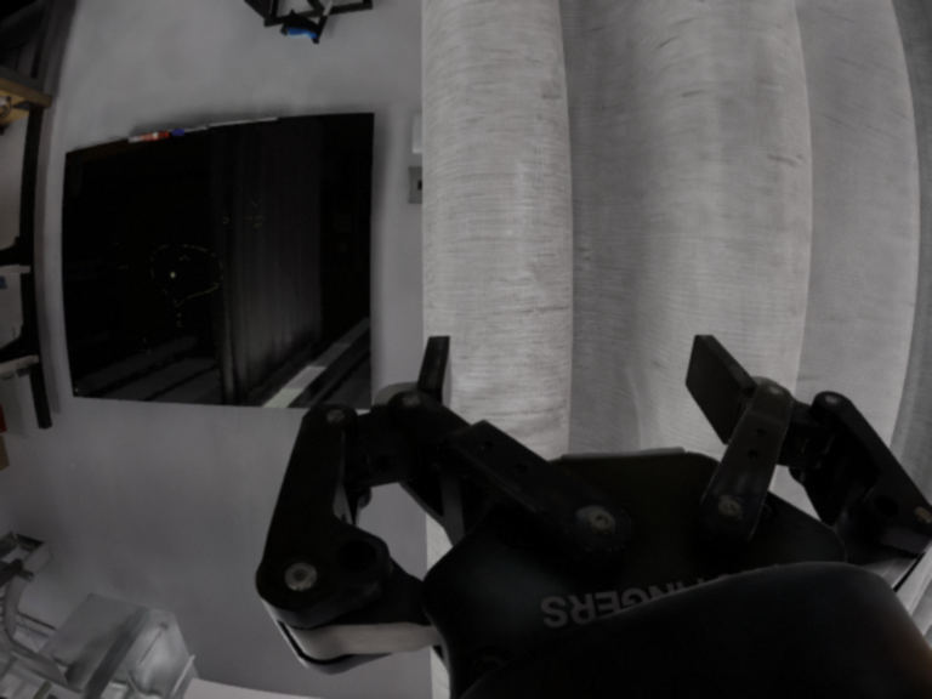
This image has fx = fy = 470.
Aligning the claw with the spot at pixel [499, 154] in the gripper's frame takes 0.023 m to the left and 0.061 m up.
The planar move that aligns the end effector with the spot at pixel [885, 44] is 0.292 m to the right and 0.196 m up.
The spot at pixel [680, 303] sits 0.117 m from the gripper's fingertips.
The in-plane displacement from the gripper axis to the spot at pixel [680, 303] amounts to 0.082 m to the right and 0.014 m down.
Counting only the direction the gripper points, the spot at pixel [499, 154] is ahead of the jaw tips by 0.092 m.
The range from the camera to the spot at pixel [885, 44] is 0.211 m.
